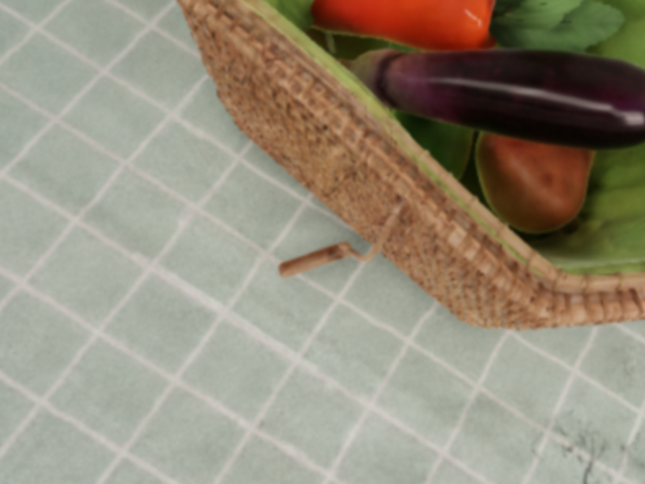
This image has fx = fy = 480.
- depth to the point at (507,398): 0.267 m
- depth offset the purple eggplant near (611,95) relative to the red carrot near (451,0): -0.029 m
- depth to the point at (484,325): 0.241 m
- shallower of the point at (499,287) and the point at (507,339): The point at (499,287)
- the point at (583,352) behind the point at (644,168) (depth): 0.039 m
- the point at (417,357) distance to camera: 0.273 m
